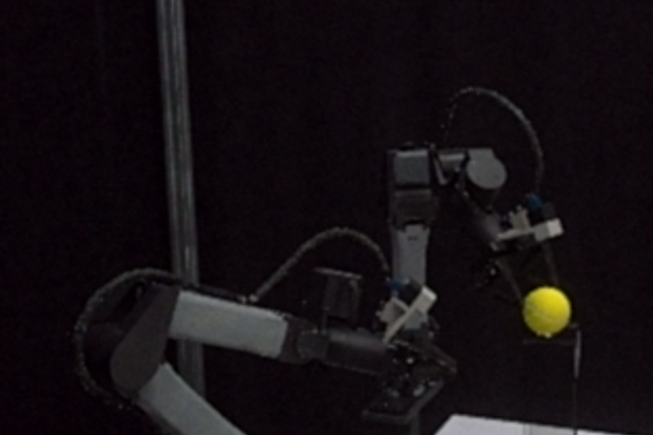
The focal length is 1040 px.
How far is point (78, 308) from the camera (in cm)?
246.8
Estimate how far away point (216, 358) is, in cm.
289.3
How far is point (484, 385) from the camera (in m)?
2.782
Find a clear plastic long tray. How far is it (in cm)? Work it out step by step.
Pixel: (559, 396)
Edges: (523, 415), (577, 415)
Size in the image = 577 - 523 = 54 px
Real size: about 7.7 cm
Depth = focal length * real size / size in the image = 1040 * 7.7 / 54 = 148.3 cm
